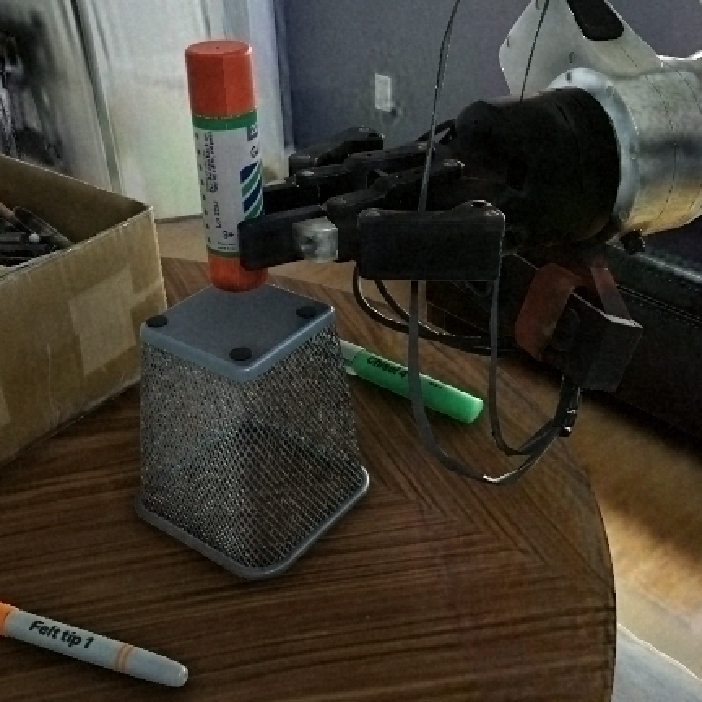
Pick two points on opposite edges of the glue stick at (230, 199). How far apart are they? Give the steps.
Actual size ≈ 7.6 cm
Edges: (224, 117), (237, 292)
Size in pixels = √((237 − 224)² + (292 − 117)²) = 175 px
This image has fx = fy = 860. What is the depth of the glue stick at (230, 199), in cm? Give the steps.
Depth = focal length × actual size / size in pixels = 860 × 7.6 / 175 = 37.3 cm
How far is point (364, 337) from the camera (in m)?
0.589
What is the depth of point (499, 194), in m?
0.370
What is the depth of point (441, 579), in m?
0.406
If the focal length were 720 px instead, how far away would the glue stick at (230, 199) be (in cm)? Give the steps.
Depth = focal length × actual size / size in pixels = 720 × 7.6 / 175 = 31.3 cm
